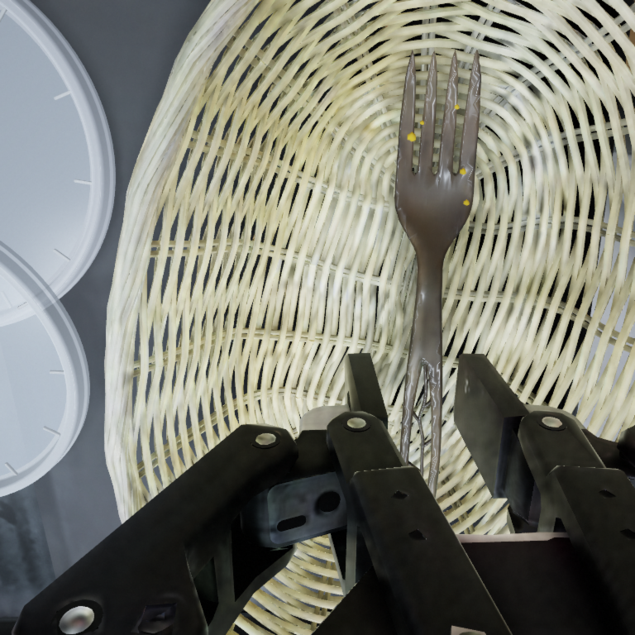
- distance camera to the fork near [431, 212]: 0.182 m
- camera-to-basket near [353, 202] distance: 0.190 m
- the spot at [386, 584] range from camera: 0.078 m
